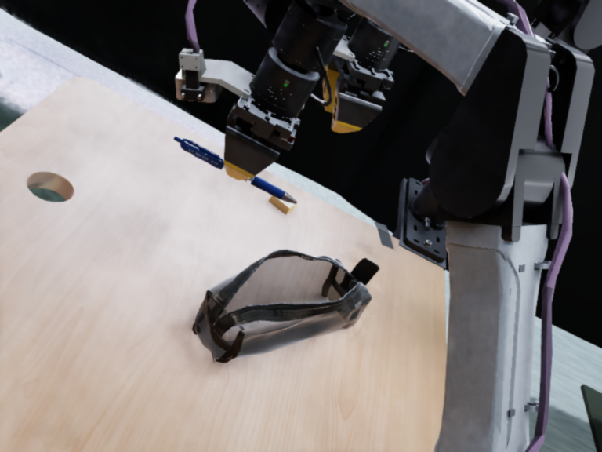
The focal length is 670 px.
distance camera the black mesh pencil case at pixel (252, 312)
~63.5cm

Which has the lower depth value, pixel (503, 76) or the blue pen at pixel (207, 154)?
pixel (503, 76)

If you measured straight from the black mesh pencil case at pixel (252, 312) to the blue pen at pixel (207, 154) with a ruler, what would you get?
~18.4cm

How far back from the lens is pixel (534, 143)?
~44.4cm

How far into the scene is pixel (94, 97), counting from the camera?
~90.6cm

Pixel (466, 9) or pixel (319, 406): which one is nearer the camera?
pixel (466, 9)

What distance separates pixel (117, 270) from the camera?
~68.9cm

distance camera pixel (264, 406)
~64.5cm

